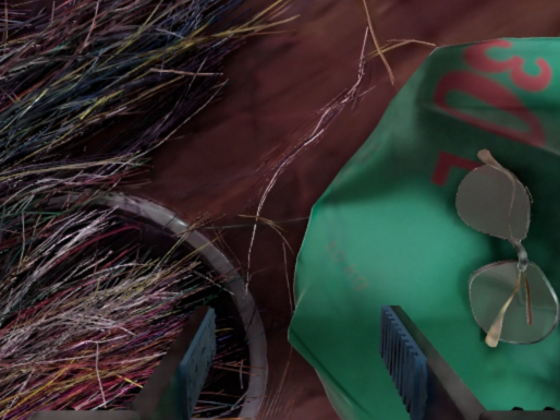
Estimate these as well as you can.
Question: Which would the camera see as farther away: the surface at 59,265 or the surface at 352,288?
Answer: the surface at 59,265

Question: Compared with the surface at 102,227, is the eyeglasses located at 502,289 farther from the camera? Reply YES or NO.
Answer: NO

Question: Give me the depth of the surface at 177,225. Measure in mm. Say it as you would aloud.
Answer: two hundred seventy-six millimetres

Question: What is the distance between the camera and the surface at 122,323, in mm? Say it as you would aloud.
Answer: two hundred fifty-four millimetres

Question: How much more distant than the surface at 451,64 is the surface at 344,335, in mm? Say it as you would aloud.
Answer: seventy-four millimetres

